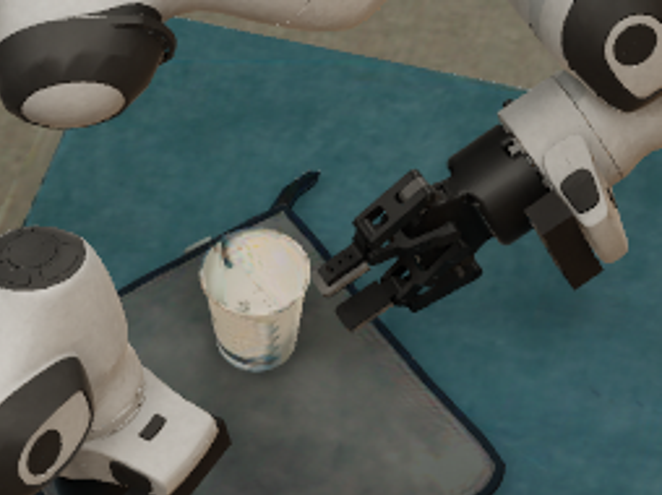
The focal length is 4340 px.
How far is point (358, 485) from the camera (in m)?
3.159
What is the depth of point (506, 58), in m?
4.264
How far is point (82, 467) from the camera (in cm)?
286.4
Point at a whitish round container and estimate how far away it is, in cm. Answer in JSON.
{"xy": [269, 293], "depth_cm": 323.6}
